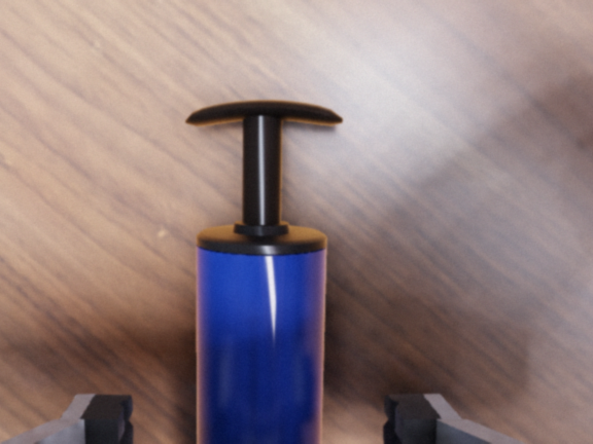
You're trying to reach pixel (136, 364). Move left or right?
Left, I think.
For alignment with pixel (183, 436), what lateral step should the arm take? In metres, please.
0.024 m left.
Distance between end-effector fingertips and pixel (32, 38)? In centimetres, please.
My estimate: 13.9 cm.
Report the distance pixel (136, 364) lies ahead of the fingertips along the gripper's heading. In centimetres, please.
Something like 3.0 cm.
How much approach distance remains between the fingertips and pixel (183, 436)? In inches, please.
About 1.1 in along the axis.
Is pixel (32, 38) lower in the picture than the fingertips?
No.
